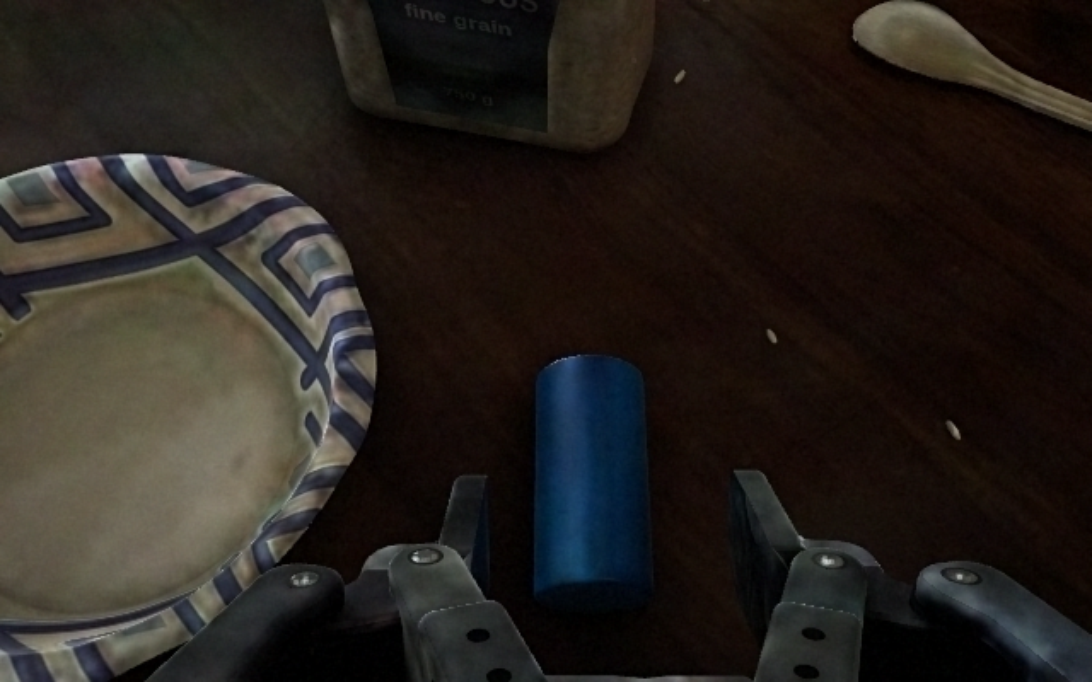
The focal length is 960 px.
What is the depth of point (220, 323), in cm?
28.6
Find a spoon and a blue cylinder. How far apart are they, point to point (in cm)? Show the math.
Spoon: at (925, 43), depth ≈ 34.6 cm
Blue cylinder: at (586, 532), depth ≈ 22.4 cm
Offset in the image plane ≈ 19.9 cm
Depth offset = 34.6 − 22.4 = 12.2 cm
Straight-line distance = √(offset in the image plane² + depth offset²) = √(19.9² + 12.2²) = 23.3 cm
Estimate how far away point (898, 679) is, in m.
0.15
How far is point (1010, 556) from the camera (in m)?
0.25
